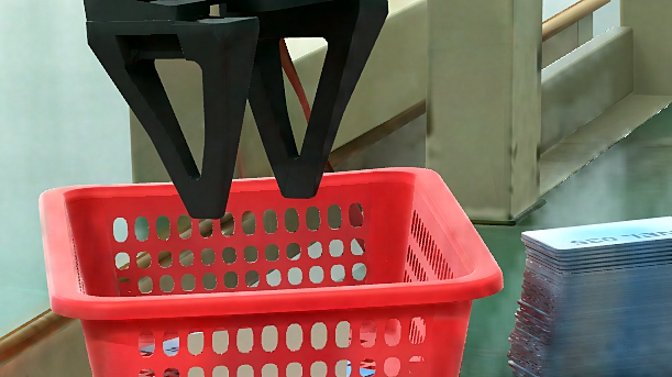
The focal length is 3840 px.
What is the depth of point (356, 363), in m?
1.319
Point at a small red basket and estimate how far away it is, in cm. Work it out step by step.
Location: (422, 251)
Endpoints: (82, 326), (471, 304)
Apparent span = sqrt((471 - 82)^2 + (326 - 304)^2) = 390 px
Real span ≈ 13.4 cm
Distance from the camera = focal length * real span / apparent span = 3840 * 13.4 / 390 = 131.9 cm
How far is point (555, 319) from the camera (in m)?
1.404
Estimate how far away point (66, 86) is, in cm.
215.3
